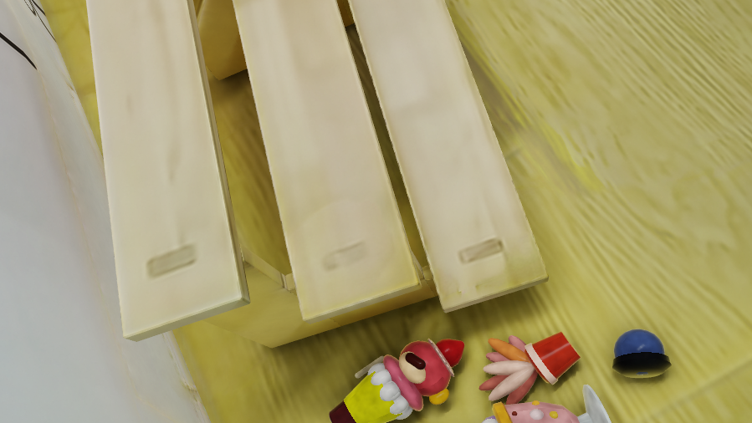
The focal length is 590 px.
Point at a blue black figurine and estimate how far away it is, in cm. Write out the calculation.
Location: (631, 344)
Edge pixels: (642, 329), (642, 377)
Size in the image = 377 - 329 = 48 px
Physical size: about 2.8 cm
Distance = focal length * physical size / size in the image = 590 * 2.8 / 48 = 34.4 cm
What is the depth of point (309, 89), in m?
0.334
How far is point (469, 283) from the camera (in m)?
0.337
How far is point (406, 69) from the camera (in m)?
0.387
